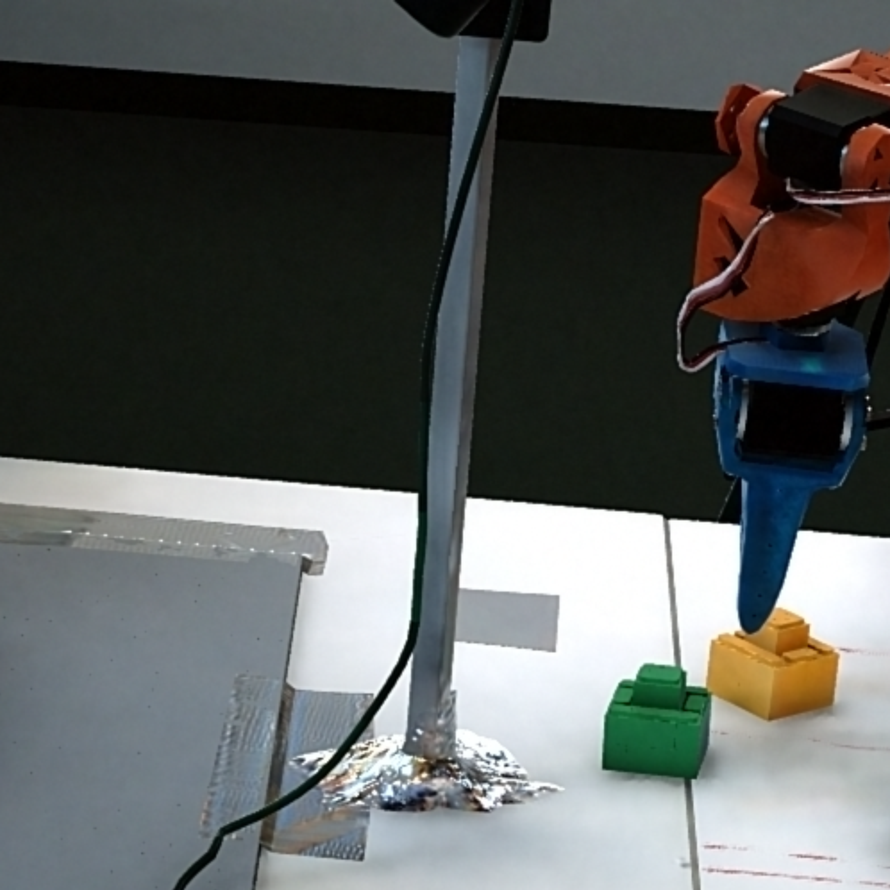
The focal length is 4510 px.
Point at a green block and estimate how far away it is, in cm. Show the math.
Pixel: (665, 742)
Endpoints: (652, 775), (663, 665)
Size in pixels = sqrt((663 - 652)^2 + (775 - 665)^2) = 111 px
True size ≈ 3.7 cm
Depth = focal length * true size / size in pixels = 4510 * 3.7 / 111 = 150.3 cm
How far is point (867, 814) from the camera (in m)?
1.480
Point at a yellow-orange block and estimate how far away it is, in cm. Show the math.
Pixel: (760, 678)
Endpoints: (709, 656), (838, 672)
Size in pixels = sqrt((838 - 709)^2 + (672 - 656)^2) = 130 px
True size ≈ 4.5 cm
Depth = focal length * true size / size in pixels = 4510 * 4.5 / 130 = 156.1 cm
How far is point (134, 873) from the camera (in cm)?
137.1
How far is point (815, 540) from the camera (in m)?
1.736
